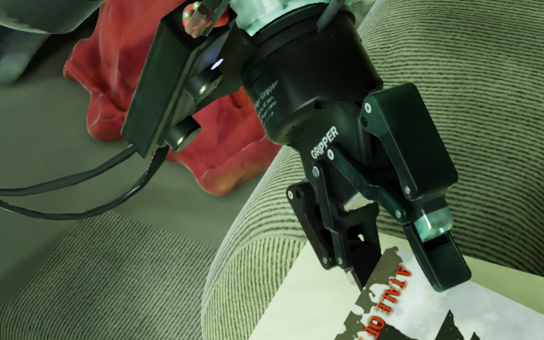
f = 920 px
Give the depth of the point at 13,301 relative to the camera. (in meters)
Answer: 1.126
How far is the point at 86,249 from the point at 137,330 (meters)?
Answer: 0.153
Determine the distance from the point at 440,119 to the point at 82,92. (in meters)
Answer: 0.745
